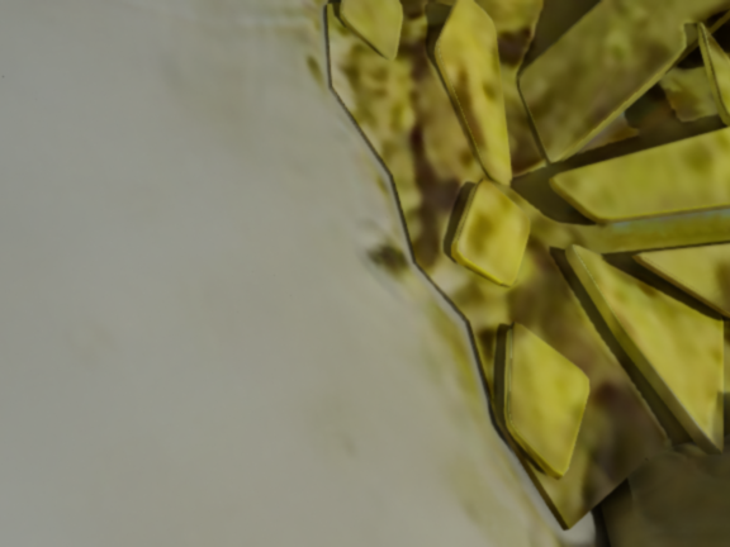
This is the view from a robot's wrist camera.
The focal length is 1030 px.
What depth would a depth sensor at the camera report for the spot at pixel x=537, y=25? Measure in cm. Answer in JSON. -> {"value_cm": 33.4}
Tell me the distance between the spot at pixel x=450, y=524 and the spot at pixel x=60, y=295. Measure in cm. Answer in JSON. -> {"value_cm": 11.0}
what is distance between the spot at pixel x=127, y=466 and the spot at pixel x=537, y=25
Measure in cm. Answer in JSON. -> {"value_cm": 19.7}
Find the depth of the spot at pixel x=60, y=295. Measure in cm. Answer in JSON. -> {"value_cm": 23.3}
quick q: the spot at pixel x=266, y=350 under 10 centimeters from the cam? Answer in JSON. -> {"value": false}
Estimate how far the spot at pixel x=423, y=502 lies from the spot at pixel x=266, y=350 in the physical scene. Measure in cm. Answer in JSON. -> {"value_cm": 5.4}
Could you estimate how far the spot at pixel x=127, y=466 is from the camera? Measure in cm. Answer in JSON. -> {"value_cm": 22.1}
